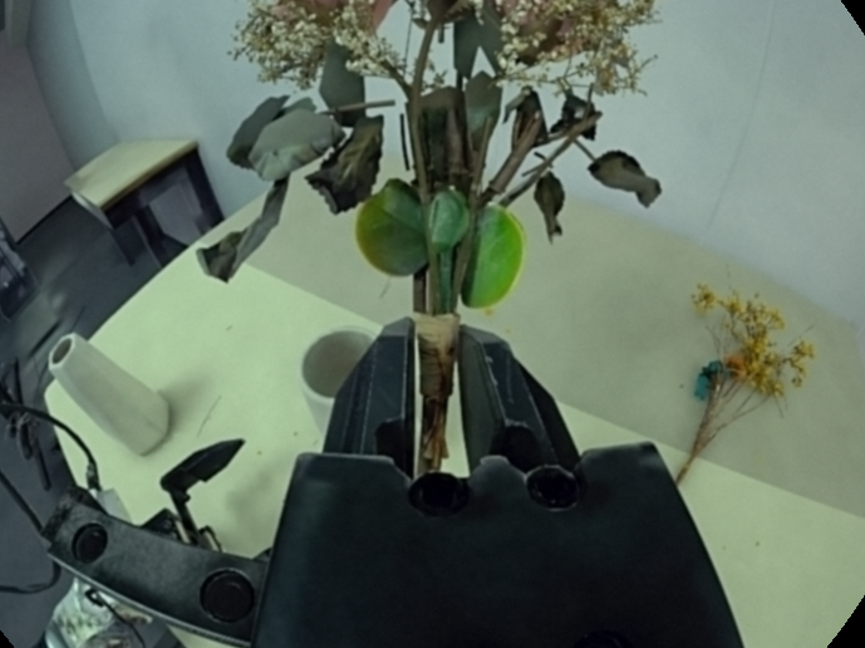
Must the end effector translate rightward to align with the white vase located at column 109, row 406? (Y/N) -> N
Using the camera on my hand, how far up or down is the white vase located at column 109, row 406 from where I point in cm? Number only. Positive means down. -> +13.7
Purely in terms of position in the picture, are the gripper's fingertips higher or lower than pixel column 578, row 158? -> lower
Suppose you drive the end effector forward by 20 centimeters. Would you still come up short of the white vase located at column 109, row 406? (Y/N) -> N
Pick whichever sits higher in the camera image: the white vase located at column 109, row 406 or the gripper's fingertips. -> the gripper's fingertips
